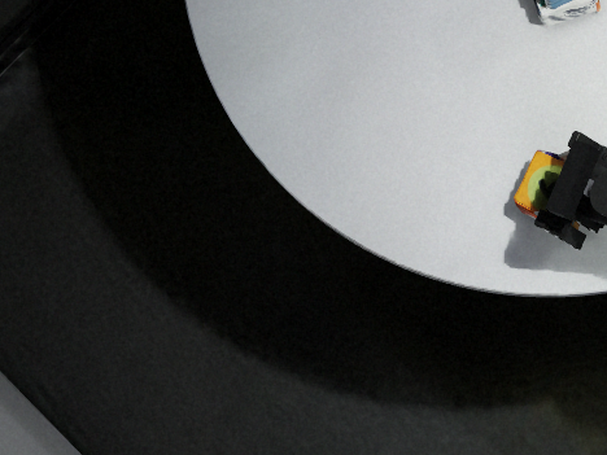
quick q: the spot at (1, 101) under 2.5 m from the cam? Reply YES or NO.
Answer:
NO.
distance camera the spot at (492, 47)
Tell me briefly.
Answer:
Roughly 4.3 m.
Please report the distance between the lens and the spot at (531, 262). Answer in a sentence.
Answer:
The depth is 4.2 m.
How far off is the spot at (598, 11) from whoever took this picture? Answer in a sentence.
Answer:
Its depth is about 4.3 m.
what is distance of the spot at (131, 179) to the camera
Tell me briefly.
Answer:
Looks like 5.1 m.
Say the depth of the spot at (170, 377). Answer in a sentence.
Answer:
I'd estimate 5.1 m.
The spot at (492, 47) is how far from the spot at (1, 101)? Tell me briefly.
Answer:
Just about 1.1 m.
